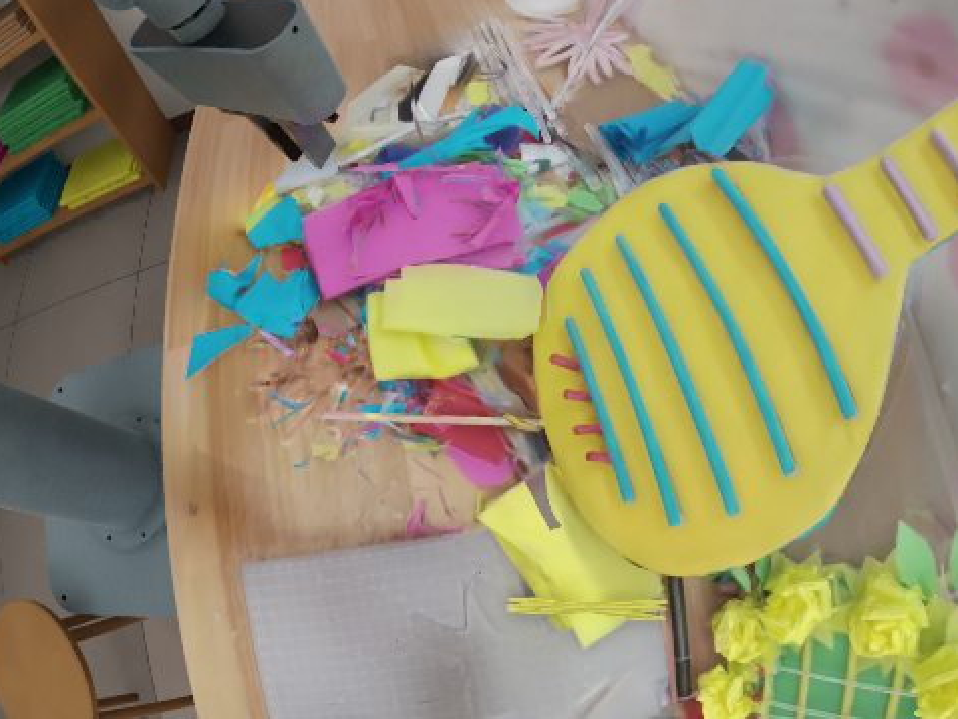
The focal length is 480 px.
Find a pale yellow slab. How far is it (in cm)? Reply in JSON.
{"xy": [447, 305], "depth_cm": 33.4}
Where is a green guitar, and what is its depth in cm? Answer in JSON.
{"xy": [860, 677], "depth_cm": 17.3}
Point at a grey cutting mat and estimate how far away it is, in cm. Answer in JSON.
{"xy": [449, 657], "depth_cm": 30.1}
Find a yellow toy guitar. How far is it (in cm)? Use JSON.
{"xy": [675, 333], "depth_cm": 24.6}
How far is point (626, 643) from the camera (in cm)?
29.5
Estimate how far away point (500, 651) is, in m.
0.300
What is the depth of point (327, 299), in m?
0.362
